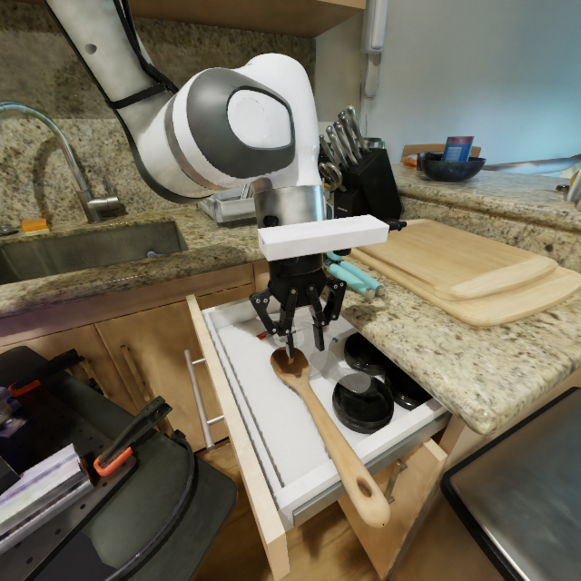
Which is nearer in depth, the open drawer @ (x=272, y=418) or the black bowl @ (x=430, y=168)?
open drawer

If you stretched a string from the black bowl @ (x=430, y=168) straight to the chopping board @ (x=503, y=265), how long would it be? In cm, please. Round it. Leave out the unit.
46

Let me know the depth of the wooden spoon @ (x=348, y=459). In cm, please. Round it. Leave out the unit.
29

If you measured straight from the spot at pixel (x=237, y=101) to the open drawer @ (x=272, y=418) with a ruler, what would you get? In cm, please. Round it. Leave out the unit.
41

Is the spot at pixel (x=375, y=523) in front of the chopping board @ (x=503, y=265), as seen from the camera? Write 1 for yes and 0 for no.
1

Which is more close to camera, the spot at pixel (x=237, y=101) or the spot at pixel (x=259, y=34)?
spot at pixel (x=237, y=101)

